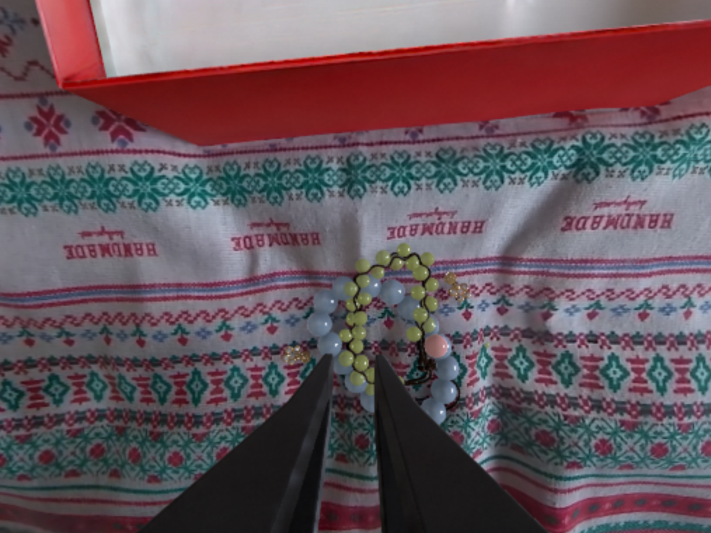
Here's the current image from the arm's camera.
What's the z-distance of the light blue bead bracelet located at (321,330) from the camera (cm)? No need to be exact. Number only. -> 13
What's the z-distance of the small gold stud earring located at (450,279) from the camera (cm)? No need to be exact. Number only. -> 13
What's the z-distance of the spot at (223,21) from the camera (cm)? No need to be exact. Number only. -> 9
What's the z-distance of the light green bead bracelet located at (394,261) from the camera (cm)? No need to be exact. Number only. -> 13
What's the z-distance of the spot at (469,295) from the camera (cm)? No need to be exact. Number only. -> 13
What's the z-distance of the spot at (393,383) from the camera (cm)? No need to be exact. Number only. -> 8
